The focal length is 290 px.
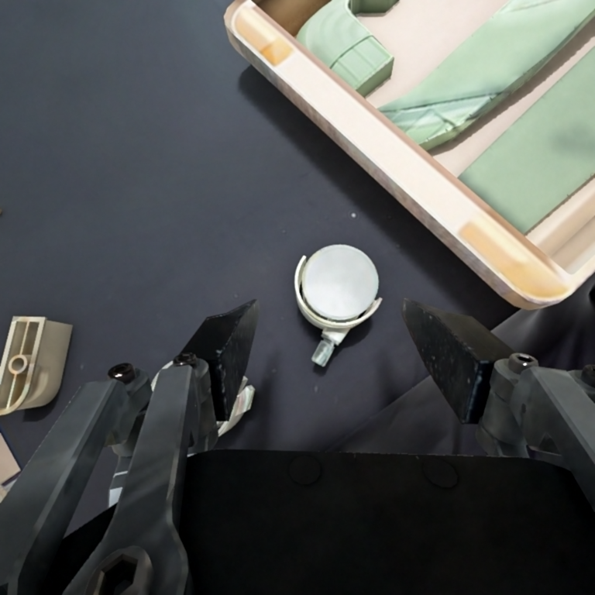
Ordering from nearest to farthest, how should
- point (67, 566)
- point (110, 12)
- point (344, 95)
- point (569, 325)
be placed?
point (67, 566)
point (344, 95)
point (110, 12)
point (569, 325)

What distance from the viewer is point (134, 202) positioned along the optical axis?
0.726ft

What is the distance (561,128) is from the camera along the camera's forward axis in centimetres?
19.3

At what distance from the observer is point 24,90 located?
25.2cm

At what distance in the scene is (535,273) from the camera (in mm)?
149

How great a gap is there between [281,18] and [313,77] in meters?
0.09

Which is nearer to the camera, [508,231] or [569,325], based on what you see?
[508,231]

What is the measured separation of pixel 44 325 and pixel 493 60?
13.23 inches

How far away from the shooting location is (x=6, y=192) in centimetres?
22.9

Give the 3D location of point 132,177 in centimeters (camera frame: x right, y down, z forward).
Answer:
(-12.8, -9.3, 22.6)

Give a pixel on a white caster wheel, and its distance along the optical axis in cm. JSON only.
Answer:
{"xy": [332, 283], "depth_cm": 16.0}

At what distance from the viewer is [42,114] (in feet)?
0.81

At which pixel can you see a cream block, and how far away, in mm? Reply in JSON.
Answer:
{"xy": [31, 342], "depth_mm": 180}

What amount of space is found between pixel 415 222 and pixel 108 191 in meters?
0.23

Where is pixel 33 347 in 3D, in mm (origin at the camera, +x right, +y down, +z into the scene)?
(-164, 31, 182)

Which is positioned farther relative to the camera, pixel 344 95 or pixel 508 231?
pixel 344 95

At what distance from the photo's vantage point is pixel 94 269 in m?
0.21

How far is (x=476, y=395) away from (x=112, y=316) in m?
0.21

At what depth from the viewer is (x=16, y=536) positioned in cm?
3.0
